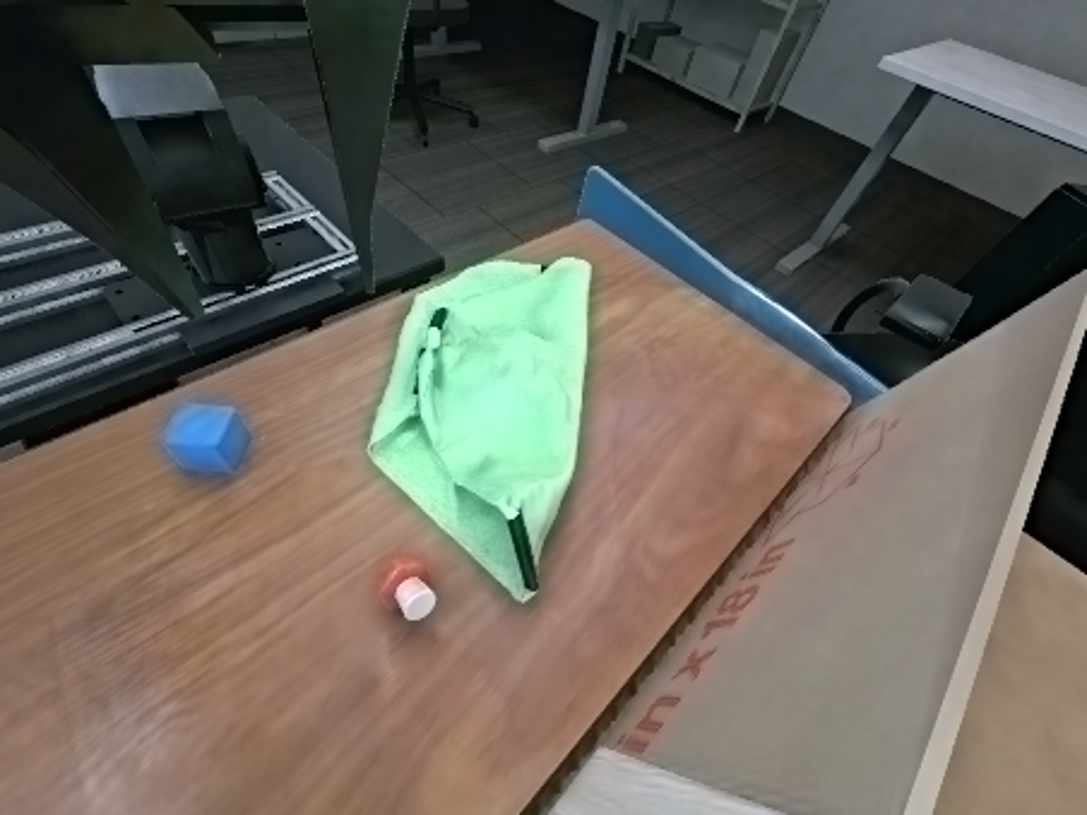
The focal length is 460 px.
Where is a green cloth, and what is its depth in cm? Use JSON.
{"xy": [518, 421], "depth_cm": 31.5}
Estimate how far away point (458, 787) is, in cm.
20.7
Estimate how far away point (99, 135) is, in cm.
14.0
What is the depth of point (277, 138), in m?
0.628
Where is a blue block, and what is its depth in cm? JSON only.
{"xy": [217, 431], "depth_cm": 25.9}
